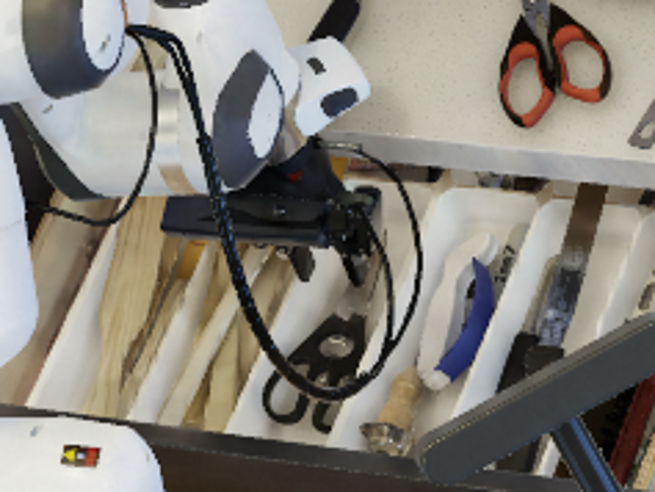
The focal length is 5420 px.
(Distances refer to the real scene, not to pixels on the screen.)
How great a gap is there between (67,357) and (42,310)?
0.160 feet

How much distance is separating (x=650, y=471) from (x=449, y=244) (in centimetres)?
37.3

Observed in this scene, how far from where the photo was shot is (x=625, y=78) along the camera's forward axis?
4250 mm

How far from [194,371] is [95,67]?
0.726 m

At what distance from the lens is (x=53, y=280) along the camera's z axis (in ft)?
14.713

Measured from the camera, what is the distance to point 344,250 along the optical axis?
14.135 feet

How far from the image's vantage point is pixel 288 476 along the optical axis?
166.34 inches

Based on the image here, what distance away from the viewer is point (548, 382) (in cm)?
322.3

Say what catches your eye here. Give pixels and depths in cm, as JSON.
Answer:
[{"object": "red handled shears", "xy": [573, 29], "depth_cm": 428.1}]

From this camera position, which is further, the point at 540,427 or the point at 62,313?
the point at 62,313

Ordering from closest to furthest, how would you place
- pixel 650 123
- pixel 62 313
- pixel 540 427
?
pixel 540 427 → pixel 650 123 → pixel 62 313

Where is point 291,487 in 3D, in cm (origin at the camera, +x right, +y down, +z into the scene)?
(-2.8, 18.9, 424.0)

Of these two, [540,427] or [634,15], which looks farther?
[634,15]

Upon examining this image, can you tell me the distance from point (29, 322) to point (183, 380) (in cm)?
70.2

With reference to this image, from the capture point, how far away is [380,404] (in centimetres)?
433.2

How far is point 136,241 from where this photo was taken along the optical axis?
4.488 m

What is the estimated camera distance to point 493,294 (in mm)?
4342

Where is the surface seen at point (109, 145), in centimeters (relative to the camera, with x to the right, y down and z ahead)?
(-16.5, -7.6, 409.4)
